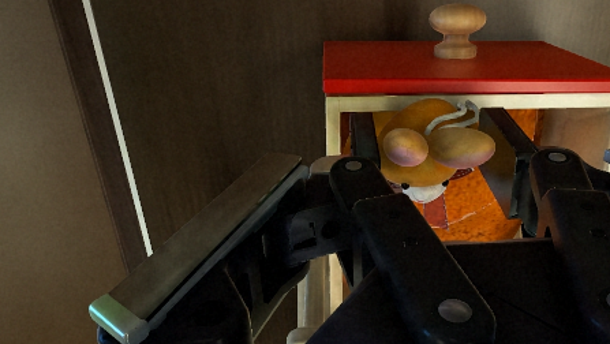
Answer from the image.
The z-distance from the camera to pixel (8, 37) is 13.3 cm.
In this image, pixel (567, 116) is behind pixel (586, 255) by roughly 13.3 cm.
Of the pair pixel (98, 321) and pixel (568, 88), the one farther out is pixel (568, 88).
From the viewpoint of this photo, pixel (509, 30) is 24.9 cm away.
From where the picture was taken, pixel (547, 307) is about 7.9 cm away.
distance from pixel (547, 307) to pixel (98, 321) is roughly 7.1 cm
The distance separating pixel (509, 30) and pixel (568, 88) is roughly 9.1 cm.
